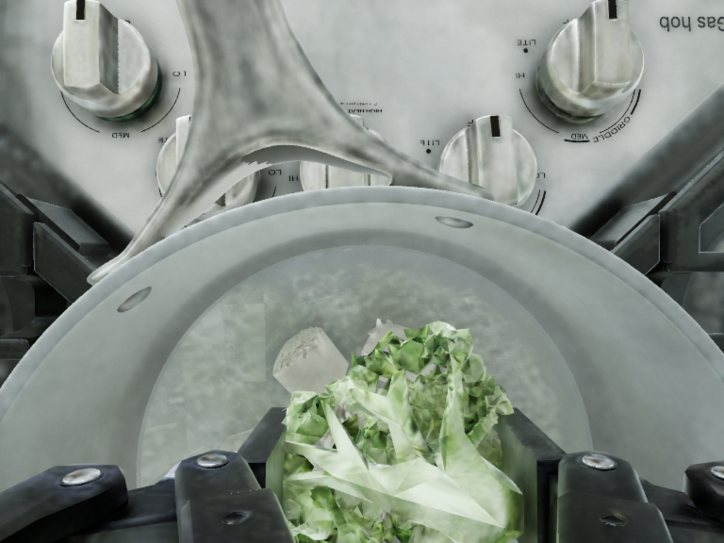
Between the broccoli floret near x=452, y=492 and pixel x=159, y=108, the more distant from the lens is pixel x=159, y=108.
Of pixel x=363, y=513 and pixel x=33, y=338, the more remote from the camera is pixel x=33, y=338.
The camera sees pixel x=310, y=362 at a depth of 207 mm.
